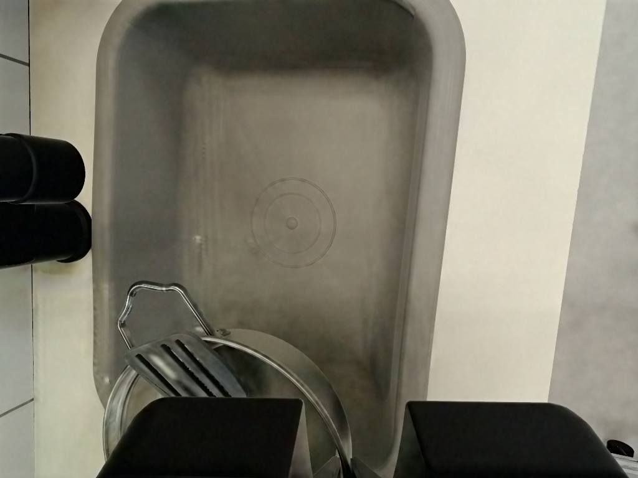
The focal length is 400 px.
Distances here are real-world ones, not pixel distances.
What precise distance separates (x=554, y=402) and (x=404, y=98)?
2.697ft

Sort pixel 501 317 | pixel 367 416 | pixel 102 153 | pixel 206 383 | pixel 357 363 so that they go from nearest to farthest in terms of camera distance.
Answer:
pixel 206 383
pixel 501 317
pixel 102 153
pixel 367 416
pixel 357 363

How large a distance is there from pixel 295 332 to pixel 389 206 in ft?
0.340

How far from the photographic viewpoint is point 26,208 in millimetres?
185

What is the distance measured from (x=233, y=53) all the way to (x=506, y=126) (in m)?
0.163

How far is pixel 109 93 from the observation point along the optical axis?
0.664 ft

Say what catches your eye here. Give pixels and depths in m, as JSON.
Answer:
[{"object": "spatula", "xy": [164, 360], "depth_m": 0.141}]

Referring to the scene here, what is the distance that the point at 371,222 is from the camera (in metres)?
0.243

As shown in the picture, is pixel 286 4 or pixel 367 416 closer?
pixel 286 4

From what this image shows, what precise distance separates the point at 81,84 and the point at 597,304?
0.885m

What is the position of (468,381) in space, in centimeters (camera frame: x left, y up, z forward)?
(-6.6, -6.3, 17.4)

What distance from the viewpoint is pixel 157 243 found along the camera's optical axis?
0.245 metres

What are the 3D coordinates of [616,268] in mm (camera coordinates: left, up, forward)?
(-561, -56, 746)

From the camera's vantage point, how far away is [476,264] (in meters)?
0.169

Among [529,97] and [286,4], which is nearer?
[529,97]

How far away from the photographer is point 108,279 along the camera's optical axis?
0.705 ft

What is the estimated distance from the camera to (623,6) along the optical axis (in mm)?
704

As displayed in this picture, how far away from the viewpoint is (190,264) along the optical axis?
0.270 metres
